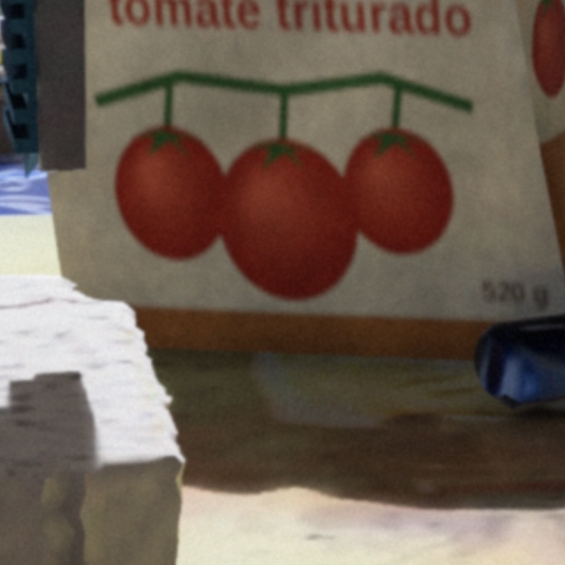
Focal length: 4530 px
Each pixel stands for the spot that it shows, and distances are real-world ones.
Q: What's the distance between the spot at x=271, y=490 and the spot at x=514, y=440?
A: The distance is about 1.6 in.
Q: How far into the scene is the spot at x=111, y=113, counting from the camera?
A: Roughly 27.7 in from the viewpoint.
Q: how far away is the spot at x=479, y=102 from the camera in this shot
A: The depth is 27.0 in.
